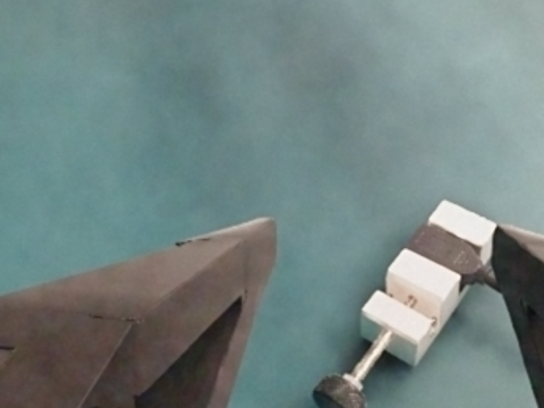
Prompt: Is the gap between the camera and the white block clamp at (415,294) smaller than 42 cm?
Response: yes

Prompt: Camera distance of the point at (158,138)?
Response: 38.0 cm

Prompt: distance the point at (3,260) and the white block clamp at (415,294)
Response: 18.5 cm

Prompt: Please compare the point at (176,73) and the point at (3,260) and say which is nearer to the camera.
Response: the point at (3,260)

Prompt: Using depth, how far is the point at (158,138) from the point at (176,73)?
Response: 5.5 cm

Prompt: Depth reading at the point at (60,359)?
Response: 9.1 cm

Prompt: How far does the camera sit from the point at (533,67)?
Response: 38.5 cm

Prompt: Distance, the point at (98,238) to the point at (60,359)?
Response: 25.3 cm

